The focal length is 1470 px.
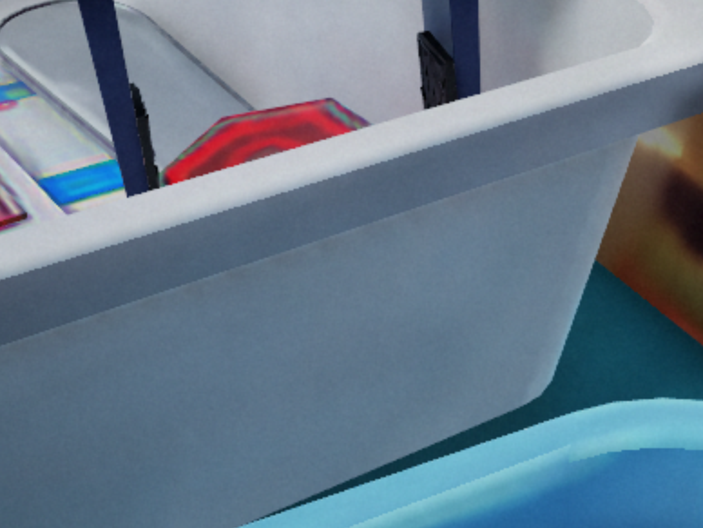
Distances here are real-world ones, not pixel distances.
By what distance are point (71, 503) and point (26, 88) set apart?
0.778 ft

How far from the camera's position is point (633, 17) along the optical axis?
0.33m

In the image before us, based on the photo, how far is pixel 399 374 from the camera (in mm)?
324

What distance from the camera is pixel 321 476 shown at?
0.33 meters

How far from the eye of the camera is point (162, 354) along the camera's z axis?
27.8 cm

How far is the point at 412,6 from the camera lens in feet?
1.31

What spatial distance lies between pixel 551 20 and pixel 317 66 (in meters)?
0.11

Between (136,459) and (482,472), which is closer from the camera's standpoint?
(482,472)

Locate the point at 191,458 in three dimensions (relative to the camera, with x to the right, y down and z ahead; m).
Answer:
(-0.033, 0.040, 0.301)

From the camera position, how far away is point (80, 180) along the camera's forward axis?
0.44 metres

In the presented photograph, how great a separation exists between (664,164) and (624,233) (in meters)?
0.03

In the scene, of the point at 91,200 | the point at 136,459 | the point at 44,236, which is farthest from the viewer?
the point at 91,200

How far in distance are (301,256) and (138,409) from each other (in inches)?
1.69

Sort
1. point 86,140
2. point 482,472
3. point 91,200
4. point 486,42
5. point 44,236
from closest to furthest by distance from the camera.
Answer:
point 482,472 → point 44,236 → point 486,42 → point 91,200 → point 86,140

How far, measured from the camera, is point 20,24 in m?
0.52

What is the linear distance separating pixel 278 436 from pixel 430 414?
4.4 centimetres

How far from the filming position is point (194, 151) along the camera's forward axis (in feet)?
1.21

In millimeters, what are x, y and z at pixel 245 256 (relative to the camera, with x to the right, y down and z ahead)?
(-19, -1, 260)

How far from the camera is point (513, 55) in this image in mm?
368

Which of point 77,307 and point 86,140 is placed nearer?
point 77,307

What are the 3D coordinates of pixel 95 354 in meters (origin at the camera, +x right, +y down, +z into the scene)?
(-0.047, 0.016, 0.268)

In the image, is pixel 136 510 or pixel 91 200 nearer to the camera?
pixel 136 510
